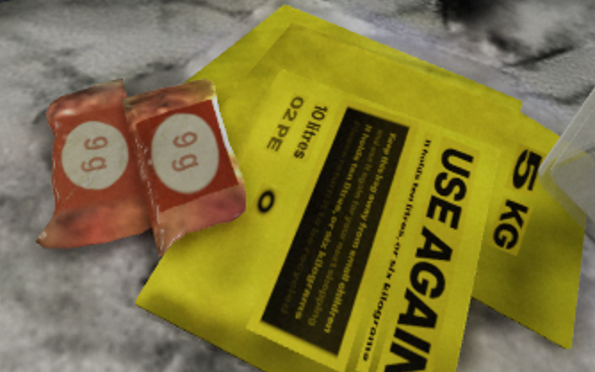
The point at (15, 84) — depth?
[a] 15.7 centimeters
[b] 24.8 centimeters
[c] 39.4 centimeters
b
What's the length of the vector from the yellow flat packet located at (374, 314) to the small red packet located at (186, 184)?
[a] 7.6 centimeters
[b] 11.5 centimeters
a
How much distance separates the camera from the point at (485, 273)?
[a] 8.1 centimeters
[b] 22.9 centimeters
[c] 13.6 centimeters
b
What is the distance between the camera and the point at (325, 298)?
[a] 12.6 centimeters
[b] 21.3 centimeters
b
I need to know if the yellow flat packet located at (374, 314) is closer than 10 centimeters to the camera.
[a] Yes
[b] No
b
